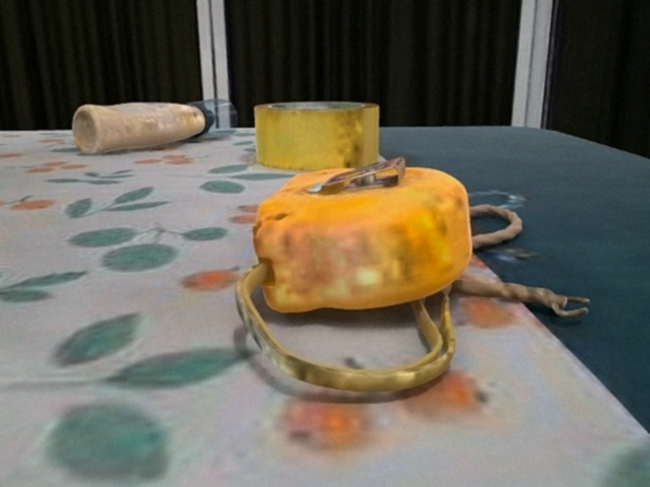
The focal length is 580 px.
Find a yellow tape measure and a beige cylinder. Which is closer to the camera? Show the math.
Yellow tape measure: pixel (387, 227), depth: about 16.3 cm
Beige cylinder: pixel (146, 121), depth: about 53.0 cm
Depths: 16.3 < 53.0
Closer: yellow tape measure
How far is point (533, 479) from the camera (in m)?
0.113
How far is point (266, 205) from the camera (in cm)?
18.4
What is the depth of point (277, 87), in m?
1.033
